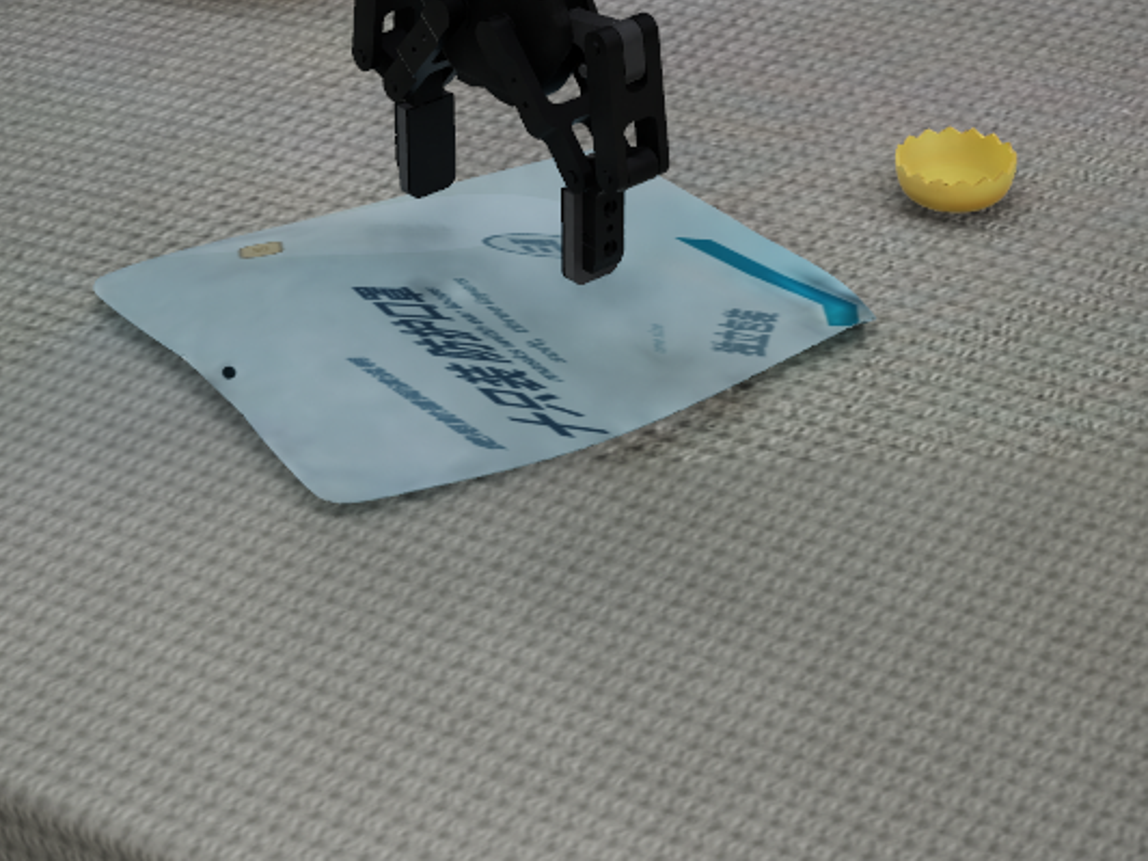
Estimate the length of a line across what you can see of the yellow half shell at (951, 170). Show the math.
Actual span ≈ 4.6 cm
Edge pixels: (896, 170), (1016, 170)
Apparent span = 1016 - 896 = 120 px
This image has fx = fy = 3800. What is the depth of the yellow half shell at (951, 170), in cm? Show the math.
Depth = focal length * actual span / apparent span = 3800 * 4.6 / 120 = 145.7 cm
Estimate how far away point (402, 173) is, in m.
1.42
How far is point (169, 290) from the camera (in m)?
1.42
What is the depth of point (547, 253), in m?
1.42
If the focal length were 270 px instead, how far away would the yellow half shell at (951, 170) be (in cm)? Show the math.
Depth = focal length * actual span / apparent span = 270 * 4.6 / 120 = 10.3 cm
